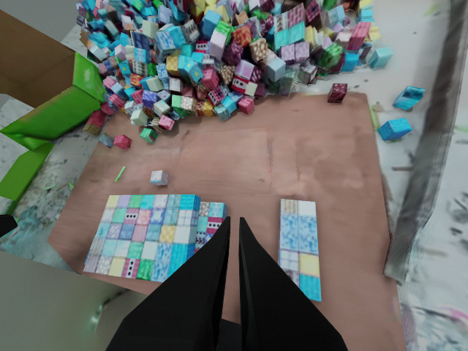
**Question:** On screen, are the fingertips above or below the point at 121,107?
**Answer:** The fingertips appear below the point at 121,107 in the shot.

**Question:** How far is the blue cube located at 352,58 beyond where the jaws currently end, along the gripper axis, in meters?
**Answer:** Looks like 0.228 m.

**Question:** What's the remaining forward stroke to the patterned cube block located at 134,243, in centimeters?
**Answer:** Something like 3.8 cm.

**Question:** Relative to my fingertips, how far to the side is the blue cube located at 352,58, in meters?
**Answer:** 0.194 m to the right to line up with the blue cube located at 352,58.

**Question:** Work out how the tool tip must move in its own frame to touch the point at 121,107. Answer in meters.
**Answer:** The hand-frame displacement from the fingertips to the point at 121,107 is 0.263 m to the left, 0.081 m up and 0.256 m forward.

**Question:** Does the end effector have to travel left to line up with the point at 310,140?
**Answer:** No.

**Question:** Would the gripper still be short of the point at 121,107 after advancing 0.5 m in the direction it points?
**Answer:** No.

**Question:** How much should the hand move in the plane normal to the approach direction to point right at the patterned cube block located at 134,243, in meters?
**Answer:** In the gripper's frame, pointing the fingers straight at the patterned cube block located at 134,243 calls for a shift of 0.130 m to the left and 0.077 m down.

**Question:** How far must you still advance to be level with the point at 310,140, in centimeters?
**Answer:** Around 14.8 cm to go.

